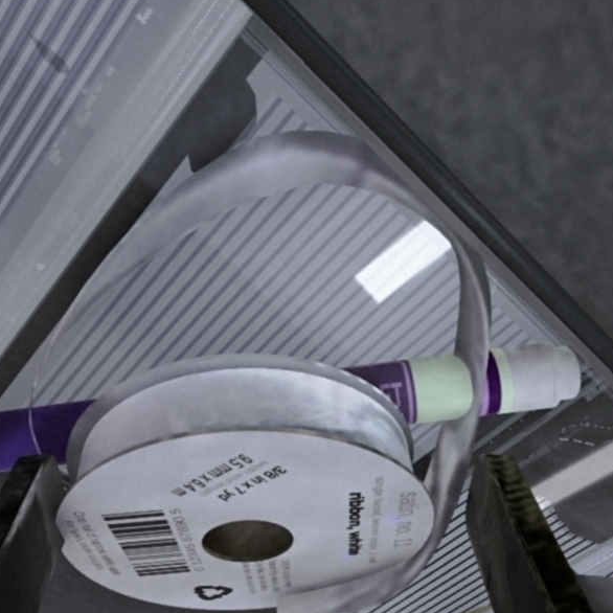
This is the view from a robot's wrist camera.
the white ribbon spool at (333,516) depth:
12.2 cm
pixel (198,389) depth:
11.1 cm
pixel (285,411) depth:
10.8 cm
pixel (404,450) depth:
12.5 cm
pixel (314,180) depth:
11.8 cm
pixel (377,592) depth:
14.1 cm
